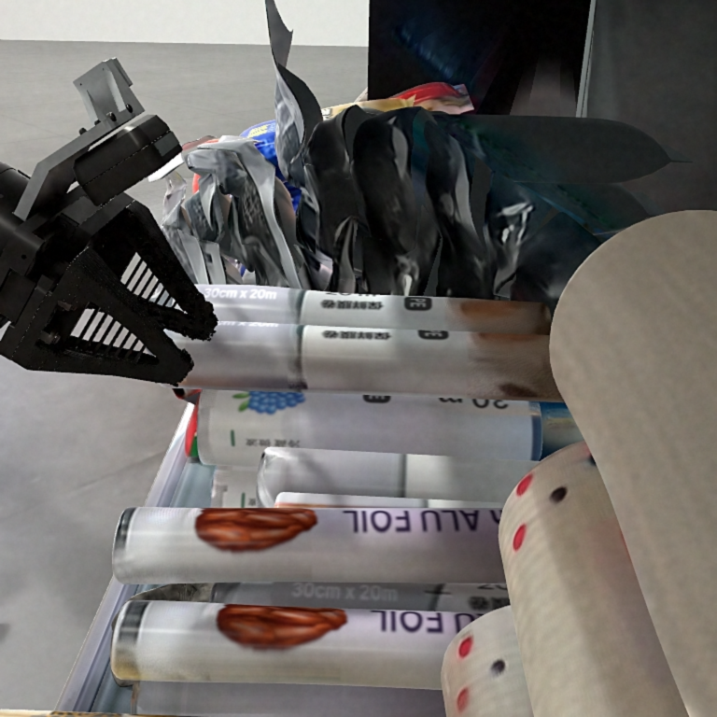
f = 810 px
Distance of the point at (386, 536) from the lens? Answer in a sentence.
The point at (386, 536) lies at roughly 375 millimetres from the camera.
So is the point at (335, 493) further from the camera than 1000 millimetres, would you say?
No
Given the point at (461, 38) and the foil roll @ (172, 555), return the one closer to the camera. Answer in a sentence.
In this photo, of the point at (461, 38) and the foil roll @ (172, 555), the one closer to the camera is the foil roll @ (172, 555).
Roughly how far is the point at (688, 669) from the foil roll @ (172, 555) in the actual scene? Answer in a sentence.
The actual distance between the point at (688, 669) and the foil roll @ (172, 555) is close to 277 millimetres.
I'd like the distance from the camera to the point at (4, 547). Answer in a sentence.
The z-distance from the camera to the point at (4, 547) is 807 millimetres.
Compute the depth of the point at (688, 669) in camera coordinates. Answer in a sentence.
The estimated depth of the point at (688, 669) from the camera is 134 millimetres.
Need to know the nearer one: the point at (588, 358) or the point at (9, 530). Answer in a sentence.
Between the point at (588, 358) and the point at (9, 530), the lens is nearest to the point at (588, 358).
